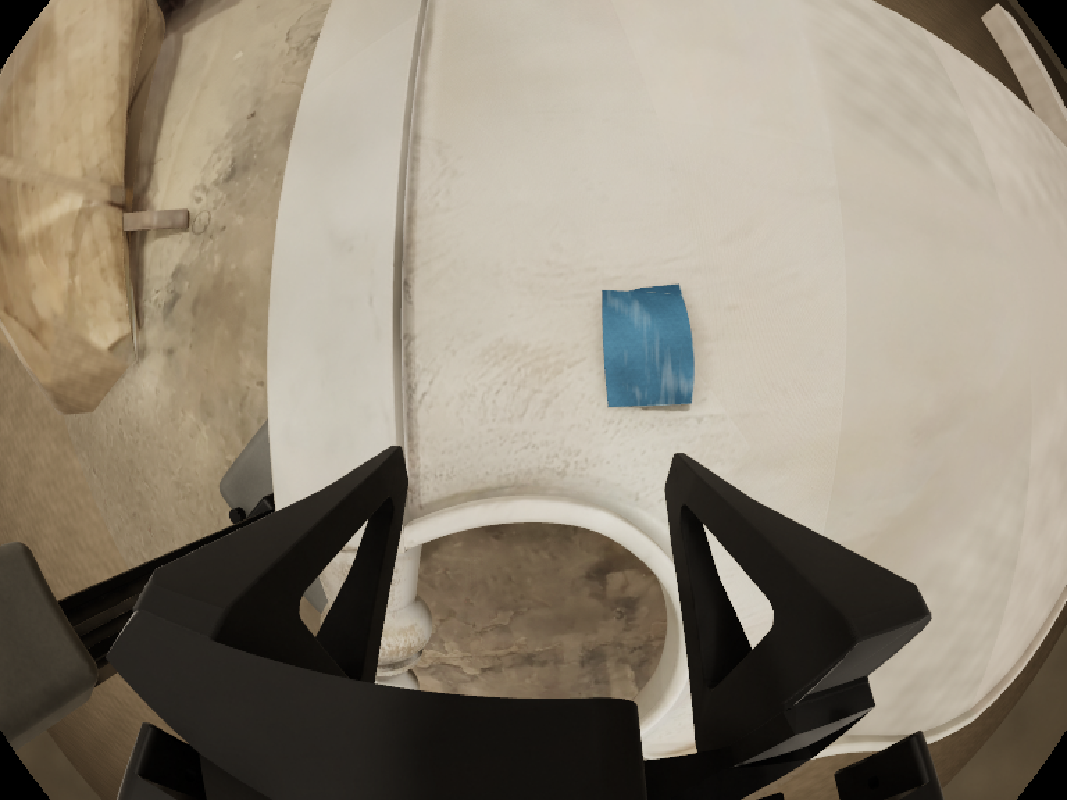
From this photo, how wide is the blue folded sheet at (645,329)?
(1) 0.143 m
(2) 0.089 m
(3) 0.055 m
(3)

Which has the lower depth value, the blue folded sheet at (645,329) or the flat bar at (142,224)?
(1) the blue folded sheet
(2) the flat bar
(1)

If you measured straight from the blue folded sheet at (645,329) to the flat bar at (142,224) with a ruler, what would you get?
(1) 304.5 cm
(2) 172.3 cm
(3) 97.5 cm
(2)

